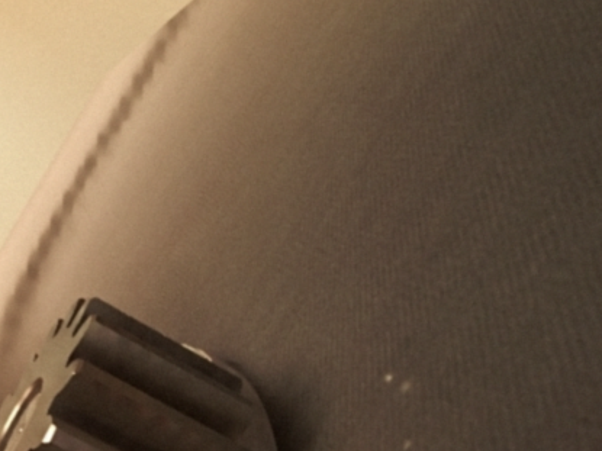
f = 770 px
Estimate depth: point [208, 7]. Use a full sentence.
Point [208, 7] is at a depth of 44.7 centimetres.
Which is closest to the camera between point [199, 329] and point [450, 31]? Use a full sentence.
Looking at point [199, 329] and point [450, 31], what sits nearer the lens is point [450, 31].
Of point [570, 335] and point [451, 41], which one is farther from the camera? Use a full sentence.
When point [451, 41] and point [570, 335] are compared by camera distance, the farther is point [451, 41].
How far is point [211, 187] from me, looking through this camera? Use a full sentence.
In camera coordinates, point [211, 187] has a depth of 22.3 centimetres.
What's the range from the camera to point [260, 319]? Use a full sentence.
The z-distance from the camera to point [260, 319] is 14.2 centimetres.
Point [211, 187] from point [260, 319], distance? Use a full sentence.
Measured in 3D, the distance from point [211, 187] to point [260, 319] is 8.8 centimetres.
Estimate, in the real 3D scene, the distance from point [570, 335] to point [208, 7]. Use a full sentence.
The direct distance between point [570, 335] and point [208, 7] works out to 40.0 centimetres.
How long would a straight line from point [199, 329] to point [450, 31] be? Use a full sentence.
The straight-line distance between point [199, 329] and point [450, 31] is 7.7 centimetres.
